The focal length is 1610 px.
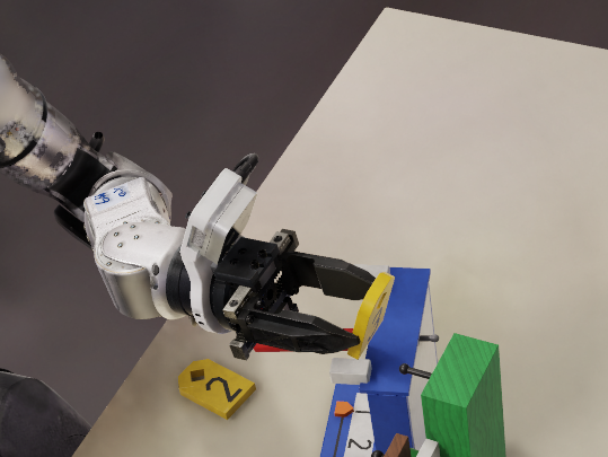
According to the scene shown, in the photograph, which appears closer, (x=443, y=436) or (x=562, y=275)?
(x=443, y=436)

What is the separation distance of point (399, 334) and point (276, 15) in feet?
6.120

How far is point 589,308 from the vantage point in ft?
4.164

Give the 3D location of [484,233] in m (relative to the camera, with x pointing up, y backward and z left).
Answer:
(-0.004, -1.344, -0.150)

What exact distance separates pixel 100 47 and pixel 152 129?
0.860ft

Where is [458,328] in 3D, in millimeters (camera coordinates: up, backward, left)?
(-79, -1272, -122)

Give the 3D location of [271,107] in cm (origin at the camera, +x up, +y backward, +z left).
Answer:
(20.2, -270.5, 5.5)

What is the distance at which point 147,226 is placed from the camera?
3.564 feet

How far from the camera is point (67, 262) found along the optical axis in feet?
8.208

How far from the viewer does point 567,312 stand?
1270mm

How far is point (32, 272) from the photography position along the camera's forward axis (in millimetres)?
2496

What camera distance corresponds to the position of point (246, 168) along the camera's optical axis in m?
1.029

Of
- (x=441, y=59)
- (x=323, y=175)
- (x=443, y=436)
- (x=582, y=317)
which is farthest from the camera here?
(x=441, y=59)

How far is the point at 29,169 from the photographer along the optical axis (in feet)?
3.912

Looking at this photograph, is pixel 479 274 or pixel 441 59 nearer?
pixel 479 274

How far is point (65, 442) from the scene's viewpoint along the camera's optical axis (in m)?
1.403

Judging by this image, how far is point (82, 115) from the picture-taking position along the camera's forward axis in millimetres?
2755

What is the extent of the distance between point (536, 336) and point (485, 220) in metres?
0.137

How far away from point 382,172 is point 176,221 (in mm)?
1155

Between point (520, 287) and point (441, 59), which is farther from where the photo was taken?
point (441, 59)

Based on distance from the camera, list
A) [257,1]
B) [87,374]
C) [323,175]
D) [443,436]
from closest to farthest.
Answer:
1. [443,436]
2. [323,175]
3. [87,374]
4. [257,1]

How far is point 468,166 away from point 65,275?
1.198 meters

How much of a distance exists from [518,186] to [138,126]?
1.420 m
